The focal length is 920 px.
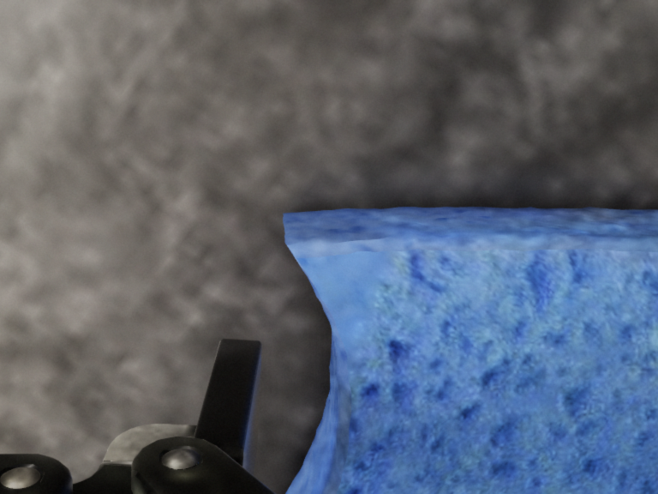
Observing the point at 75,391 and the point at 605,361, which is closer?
the point at 605,361

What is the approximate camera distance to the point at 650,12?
0.159 meters

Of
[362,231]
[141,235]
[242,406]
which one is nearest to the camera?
[242,406]

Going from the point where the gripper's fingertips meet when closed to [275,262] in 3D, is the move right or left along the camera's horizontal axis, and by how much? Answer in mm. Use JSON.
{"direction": "left", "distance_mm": 42}

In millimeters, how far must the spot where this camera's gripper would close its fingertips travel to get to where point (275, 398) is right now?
44

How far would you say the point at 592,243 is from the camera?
0.147 m

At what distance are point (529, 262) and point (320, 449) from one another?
0.185 ft

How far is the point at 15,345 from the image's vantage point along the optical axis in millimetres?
182

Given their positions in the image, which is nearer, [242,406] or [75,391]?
[242,406]

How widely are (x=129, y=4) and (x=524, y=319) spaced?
3.42 inches

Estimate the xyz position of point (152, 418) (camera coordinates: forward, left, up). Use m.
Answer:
(0.186, 0.036, -0.035)

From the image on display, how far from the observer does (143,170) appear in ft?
0.559

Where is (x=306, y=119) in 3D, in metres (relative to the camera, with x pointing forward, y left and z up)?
(0.167, 0.004, 0.023)

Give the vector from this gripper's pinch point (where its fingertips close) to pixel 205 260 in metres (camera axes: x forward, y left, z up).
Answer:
(0.003, 0.055, 0.022)

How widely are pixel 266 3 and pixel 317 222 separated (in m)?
0.039

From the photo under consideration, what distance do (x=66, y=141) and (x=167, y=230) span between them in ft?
0.081

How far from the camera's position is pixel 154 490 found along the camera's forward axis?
0.354ft

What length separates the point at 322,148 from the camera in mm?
168

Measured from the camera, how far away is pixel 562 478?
15.8 centimetres

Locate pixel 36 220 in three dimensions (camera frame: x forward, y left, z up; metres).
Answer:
(0.174, 0.056, 0.005)

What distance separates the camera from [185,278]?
17.7cm

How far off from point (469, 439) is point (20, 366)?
0.090 meters

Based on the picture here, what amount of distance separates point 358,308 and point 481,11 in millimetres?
56

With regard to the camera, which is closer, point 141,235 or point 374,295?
point 374,295

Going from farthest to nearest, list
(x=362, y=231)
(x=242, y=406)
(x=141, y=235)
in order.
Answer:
1. (x=141, y=235)
2. (x=362, y=231)
3. (x=242, y=406)

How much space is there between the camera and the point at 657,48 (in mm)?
161
